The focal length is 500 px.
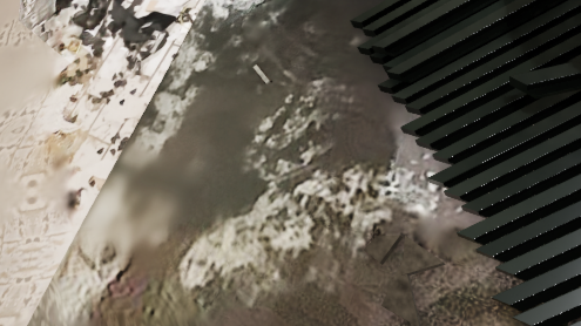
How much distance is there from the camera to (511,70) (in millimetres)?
326

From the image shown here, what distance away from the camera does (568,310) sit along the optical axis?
0.267 metres

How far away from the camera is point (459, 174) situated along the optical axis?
31.7 centimetres

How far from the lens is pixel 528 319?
0.273 metres

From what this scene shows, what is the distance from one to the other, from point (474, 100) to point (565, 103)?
0.054m

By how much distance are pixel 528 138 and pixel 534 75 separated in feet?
0.177

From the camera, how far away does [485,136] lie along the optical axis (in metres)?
0.318

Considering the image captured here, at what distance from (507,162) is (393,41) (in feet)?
0.392

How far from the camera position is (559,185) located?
289 mm

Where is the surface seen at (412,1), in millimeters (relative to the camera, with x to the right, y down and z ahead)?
(98, -125, 379)

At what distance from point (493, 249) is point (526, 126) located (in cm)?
8.4

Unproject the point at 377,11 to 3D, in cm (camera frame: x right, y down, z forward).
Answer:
(7.3, -12.1, 39.1)

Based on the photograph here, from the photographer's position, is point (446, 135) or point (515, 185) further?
point (446, 135)

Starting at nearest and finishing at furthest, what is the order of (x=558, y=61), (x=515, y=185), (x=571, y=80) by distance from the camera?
(x=571, y=80)
(x=515, y=185)
(x=558, y=61)

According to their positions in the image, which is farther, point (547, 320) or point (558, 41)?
point (558, 41)

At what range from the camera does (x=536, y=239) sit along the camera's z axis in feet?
0.952

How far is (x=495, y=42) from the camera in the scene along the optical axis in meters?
0.338
